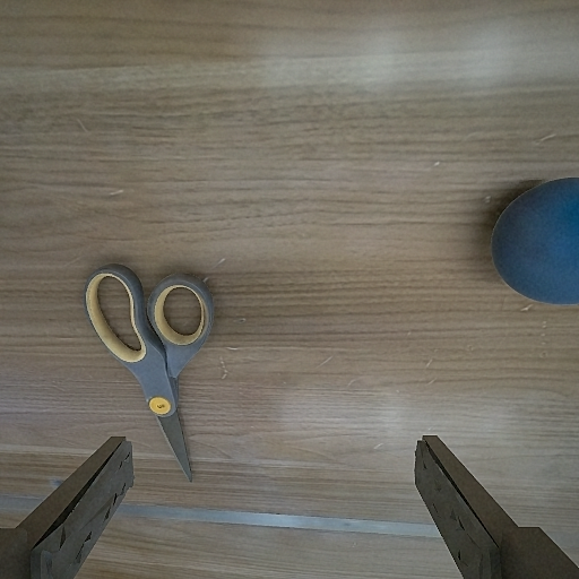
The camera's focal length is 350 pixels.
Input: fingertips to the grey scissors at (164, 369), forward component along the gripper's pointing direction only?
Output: 13.5 centimeters.
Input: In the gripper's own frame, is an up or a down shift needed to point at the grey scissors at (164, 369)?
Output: Down.
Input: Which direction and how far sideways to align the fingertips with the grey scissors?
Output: Left by 8.2 centimeters.
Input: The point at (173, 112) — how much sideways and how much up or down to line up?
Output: Left by 5.5 centimeters, up by 13.2 centimeters.
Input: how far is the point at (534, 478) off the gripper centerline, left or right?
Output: Right by 19.3 centimeters.
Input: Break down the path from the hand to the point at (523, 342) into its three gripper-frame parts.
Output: Right by 15.1 centimeters, up by 0.4 centimeters, forward by 11.4 centimeters.
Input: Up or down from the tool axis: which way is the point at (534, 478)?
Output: Down.
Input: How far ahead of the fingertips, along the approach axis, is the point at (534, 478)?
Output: 14.9 centimeters.
